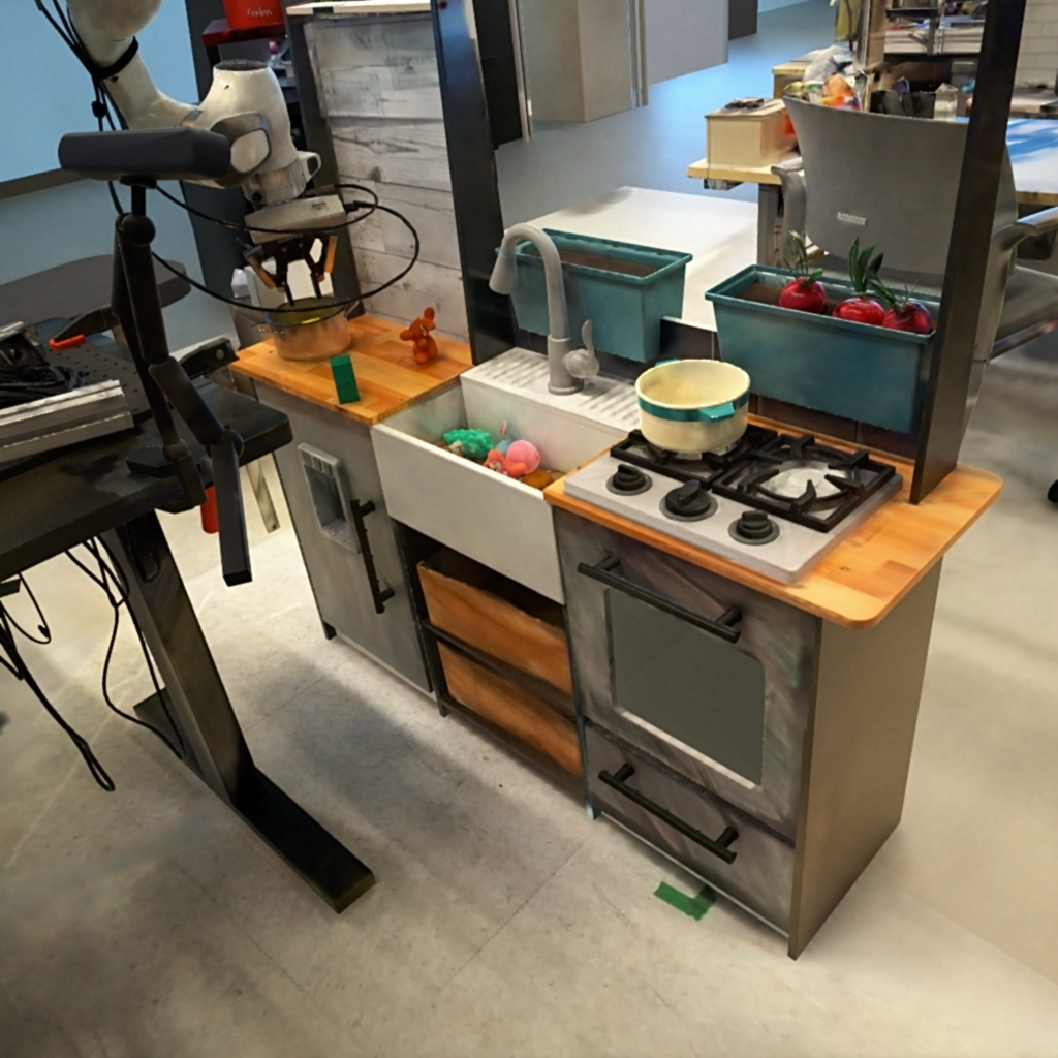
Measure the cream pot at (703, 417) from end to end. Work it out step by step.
Real size ≈ 11.7 cm
Endpoints: (638, 406), (747, 406)
Size in pixels = 747 - 638 = 109 px
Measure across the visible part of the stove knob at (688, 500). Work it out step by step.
Real size ≈ 4.6 cm
Endpoints: (668, 510), (707, 492)
Size in pixels = √((707 - 668)² + (510 - 492)²) = 43 px
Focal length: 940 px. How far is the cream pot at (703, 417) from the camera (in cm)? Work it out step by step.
Distance from the camera = focal length · real size / size in pixels = 940 · 11.7 / 109 = 100.9 cm
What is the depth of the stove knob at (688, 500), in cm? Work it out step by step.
Distance from the camera = focal length · real size / size in pixels = 940 · 4.6 / 43 = 100.6 cm
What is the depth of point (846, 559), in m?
0.89
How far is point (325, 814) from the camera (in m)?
1.44
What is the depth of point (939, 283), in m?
1.74
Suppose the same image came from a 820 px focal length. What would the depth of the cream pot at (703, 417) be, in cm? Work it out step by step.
Distance from the camera = focal length · real size / size in pixels = 820 · 11.7 / 109 = 88.0 cm
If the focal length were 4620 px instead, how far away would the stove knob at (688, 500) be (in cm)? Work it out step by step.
Distance from the camera = focal length · real size / size in pixels = 4620 · 4.6 / 43 = 494.2 cm
